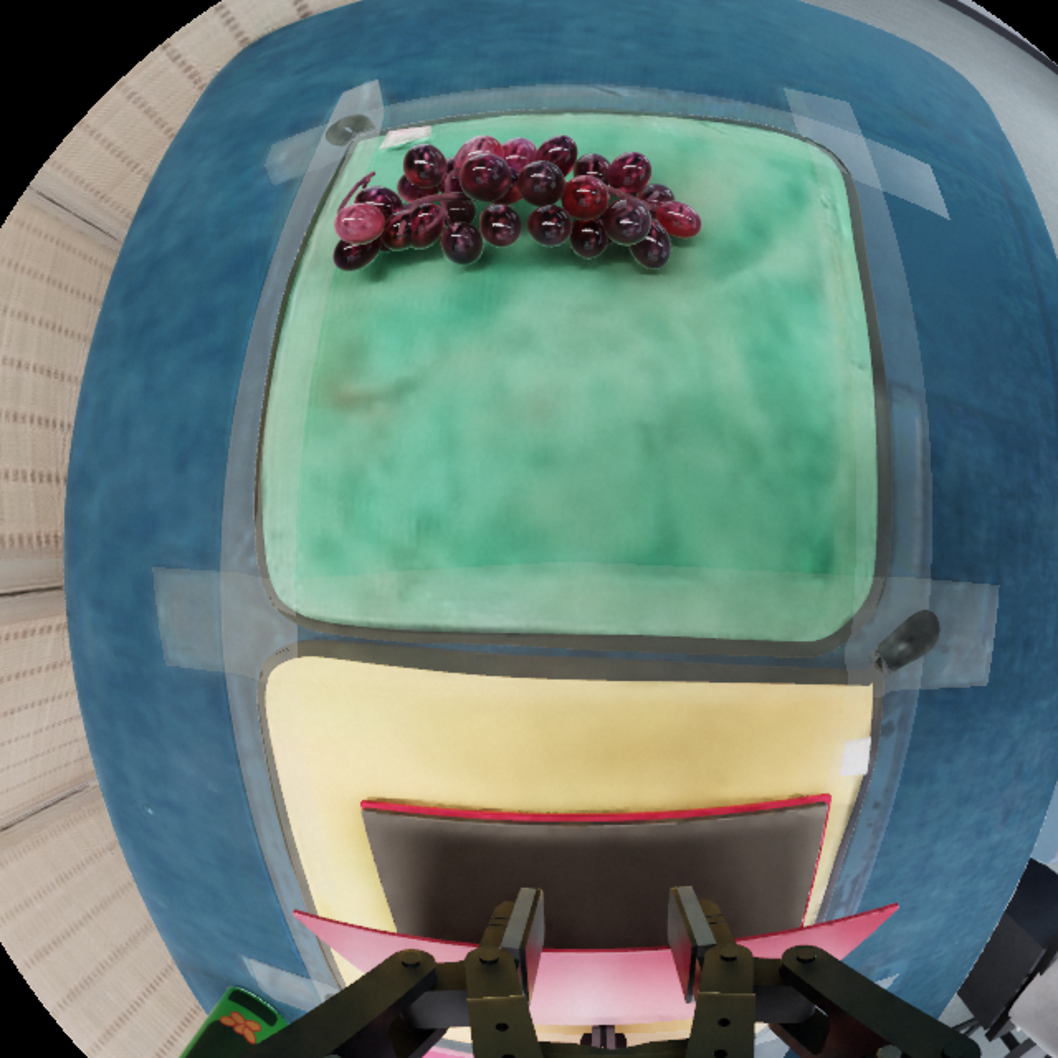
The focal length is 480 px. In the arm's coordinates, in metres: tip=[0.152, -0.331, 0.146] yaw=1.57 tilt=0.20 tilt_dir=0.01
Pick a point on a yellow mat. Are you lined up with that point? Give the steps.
Yellow mat: pixel (496, 719)
Where the gripper would land: (603, 819)
Gap right in the picture: about -0.045 m
Gap up in the picture: about 0.045 m
Picture right, in the arm's axes = (cos(yaw), sin(yaw)) = (cos(1.57), sin(1.57)) = (0.001, 1.000)
Picture up, in the arm's axes = (-sin(yaw), cos(yaw)) = (-1.000, 0.001)
Move = gap right * picture right + gap up * picture up = -0.045 * (0.001, 1.000) + 0.045 * (-1.000, 0.001) = (-0.045, -0.045) m
New position = tip + move = (0.152, -0.331) + (-0.045, -0.045) = (0.107, -0.376) m
Distance to move = sqrt((-0.045)^2 + (-0.045)^2) = 0.064 m
Lined up (within 0.02 m)? 0.064 >= 0.02, so no
